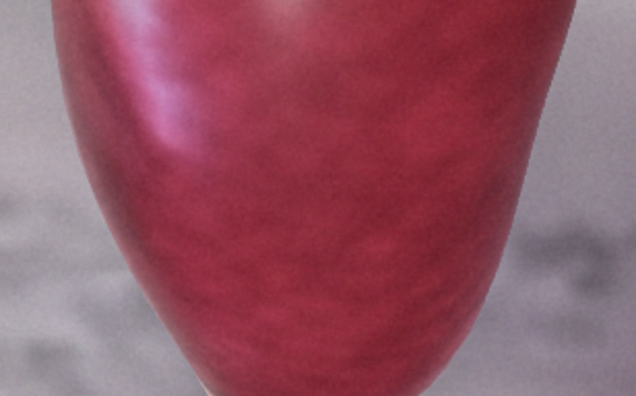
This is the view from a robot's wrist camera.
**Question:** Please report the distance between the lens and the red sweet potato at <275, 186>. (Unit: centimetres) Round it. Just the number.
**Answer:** 10

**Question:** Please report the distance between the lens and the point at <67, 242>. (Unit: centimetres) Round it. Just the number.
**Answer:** 16

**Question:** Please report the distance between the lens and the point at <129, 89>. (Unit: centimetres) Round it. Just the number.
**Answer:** 10

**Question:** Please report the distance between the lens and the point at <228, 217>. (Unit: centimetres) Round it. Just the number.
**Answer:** 11

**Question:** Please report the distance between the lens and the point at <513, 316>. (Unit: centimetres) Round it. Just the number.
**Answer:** 16

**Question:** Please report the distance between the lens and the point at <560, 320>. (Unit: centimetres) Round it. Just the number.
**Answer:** 16

